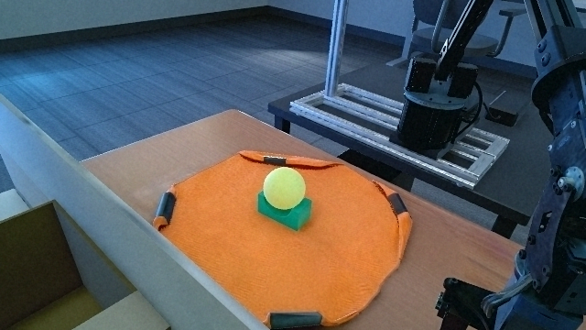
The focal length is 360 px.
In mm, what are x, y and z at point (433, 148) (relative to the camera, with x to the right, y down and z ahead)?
(228, -26, 592)

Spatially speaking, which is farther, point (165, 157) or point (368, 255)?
point (165, 157)

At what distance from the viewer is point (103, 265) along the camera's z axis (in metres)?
0.35

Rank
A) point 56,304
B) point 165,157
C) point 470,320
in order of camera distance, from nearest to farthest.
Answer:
point 470,320
point 56,304
point 165,157

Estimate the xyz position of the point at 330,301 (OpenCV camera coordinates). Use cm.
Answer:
(3.7, 13.4, 35.8)

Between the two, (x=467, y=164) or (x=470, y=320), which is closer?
(x=470, y=320)

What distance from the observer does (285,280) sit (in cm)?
37.4

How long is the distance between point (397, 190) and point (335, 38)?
14.47 inches

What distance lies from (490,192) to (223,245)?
0.42m

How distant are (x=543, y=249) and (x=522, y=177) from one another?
483mm

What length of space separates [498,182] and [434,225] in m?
0.20

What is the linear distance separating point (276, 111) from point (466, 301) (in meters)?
0.60

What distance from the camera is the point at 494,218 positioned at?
1.59 metres

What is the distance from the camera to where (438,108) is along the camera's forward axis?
553mm

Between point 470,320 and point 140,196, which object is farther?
point 140,196

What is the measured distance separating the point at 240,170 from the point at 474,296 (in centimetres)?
35.9

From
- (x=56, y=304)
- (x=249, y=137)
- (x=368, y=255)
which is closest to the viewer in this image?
(x=368, y=255)

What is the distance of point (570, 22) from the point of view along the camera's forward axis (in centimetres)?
24.5

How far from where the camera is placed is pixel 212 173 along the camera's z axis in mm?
527

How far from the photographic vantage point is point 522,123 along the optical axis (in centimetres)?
79.2

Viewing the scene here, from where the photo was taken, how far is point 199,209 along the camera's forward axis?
46.0 centimetres

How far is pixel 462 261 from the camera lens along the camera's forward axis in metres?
0.41

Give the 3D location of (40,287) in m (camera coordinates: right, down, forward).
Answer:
(-0.305, 0.148, 0.441)
